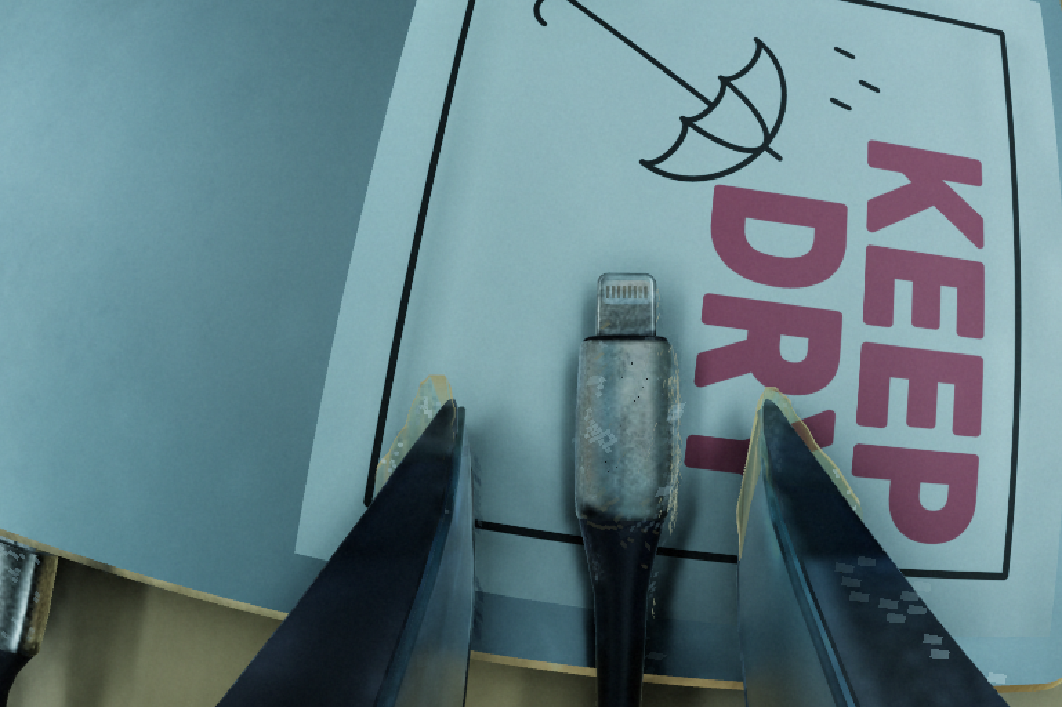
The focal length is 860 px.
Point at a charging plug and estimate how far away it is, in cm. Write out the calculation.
Pixel: (638, 449)
Opposite edges: (576, 508), (683, 508)
Size in the image = 683 - 576 = 107 px
Real size ~ 1.1 cm
Depth = focal length * real size / size in the image = 860 * 1.1 / 107 = 8.8 cm
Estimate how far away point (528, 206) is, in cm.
10.2
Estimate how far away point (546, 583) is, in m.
0.09
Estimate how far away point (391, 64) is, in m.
0.11
